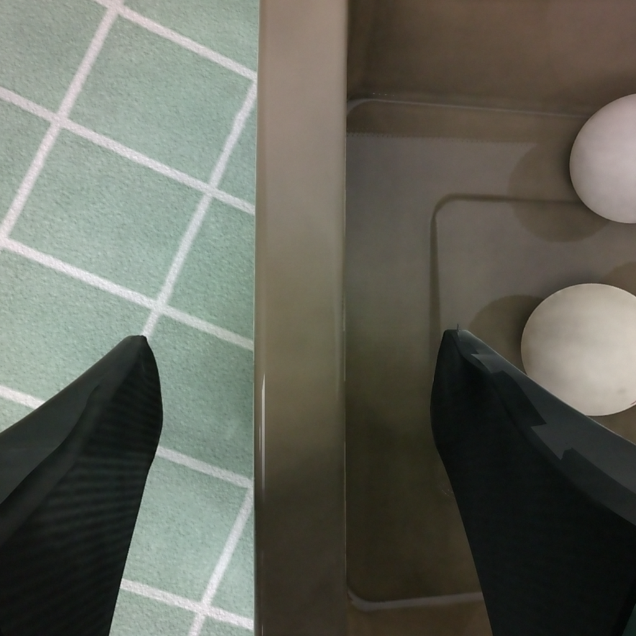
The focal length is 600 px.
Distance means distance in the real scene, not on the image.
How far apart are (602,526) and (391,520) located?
5.40 inches

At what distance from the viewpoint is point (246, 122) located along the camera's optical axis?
190mm

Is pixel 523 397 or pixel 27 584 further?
pixel 523 397

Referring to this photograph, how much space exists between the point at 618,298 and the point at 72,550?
15.5 cm

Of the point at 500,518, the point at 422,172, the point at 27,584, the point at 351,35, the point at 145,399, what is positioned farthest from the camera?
the point at 422,172

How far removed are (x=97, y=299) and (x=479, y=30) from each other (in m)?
0.135

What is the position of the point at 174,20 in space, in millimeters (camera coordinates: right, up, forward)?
(-45, 93, 188)

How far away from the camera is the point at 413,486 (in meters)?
0.194

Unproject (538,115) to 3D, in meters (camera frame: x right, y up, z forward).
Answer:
(0.076, 0.070, 0.209)

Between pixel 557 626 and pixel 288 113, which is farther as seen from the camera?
pixel 288 113

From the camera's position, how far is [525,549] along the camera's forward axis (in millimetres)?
82

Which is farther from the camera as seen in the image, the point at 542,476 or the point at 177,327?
the point at 177,327

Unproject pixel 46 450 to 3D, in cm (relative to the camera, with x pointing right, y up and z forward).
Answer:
(-3.4, -1.7, 7.5)

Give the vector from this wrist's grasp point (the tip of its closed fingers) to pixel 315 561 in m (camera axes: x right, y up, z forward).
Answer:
(0.002, -0.029, -0.024)

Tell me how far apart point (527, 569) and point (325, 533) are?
1.25 inches

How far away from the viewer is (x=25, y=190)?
0.577 ft

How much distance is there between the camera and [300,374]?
98 millimetres

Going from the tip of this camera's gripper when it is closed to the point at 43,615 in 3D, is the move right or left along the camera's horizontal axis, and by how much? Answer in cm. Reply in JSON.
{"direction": "left", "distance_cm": 2.8}

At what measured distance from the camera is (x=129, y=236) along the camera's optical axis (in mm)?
181

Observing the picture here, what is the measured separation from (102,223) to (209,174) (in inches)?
1.41

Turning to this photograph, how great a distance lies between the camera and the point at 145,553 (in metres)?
0.178

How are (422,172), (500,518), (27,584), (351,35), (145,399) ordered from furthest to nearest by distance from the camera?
(422,172) > (351,35) > (145,399) > (500,518) > (27,584)

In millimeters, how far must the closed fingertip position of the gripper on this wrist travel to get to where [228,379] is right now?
70

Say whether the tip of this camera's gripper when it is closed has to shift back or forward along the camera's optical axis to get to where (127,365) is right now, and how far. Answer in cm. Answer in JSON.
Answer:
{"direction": "back", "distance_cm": 2.1}

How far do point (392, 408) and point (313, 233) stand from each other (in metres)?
0.107

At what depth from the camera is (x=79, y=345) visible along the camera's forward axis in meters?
0.176

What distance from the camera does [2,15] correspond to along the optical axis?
177 millimetres
